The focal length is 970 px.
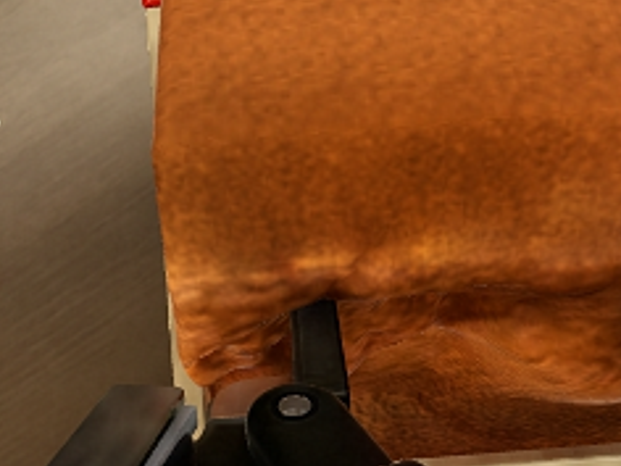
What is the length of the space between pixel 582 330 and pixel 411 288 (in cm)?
3.2

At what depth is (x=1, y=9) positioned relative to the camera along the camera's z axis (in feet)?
0.942

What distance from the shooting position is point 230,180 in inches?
5.67

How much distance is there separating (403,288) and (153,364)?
149 mm

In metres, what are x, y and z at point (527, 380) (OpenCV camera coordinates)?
(0.039, 0.026, 0.180)

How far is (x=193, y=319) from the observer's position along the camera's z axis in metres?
0.155

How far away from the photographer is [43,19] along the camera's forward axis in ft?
0.942

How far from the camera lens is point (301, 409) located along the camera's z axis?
120 mm

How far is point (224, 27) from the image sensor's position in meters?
0.155

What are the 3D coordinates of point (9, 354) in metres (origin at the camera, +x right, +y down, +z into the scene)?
(-0.088, 0.035, 0.286)

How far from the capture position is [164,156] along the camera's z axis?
5.60 inches

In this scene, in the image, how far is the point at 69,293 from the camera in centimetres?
28.6

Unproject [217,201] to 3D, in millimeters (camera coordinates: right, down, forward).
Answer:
(-14, -5, 145)

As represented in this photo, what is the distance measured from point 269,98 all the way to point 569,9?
51 mm

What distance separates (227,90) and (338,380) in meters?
0.047

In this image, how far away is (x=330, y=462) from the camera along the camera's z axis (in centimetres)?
10.9

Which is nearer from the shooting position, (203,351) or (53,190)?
(203,351)

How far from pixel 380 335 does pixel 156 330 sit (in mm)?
125

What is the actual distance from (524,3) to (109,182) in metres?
0.163
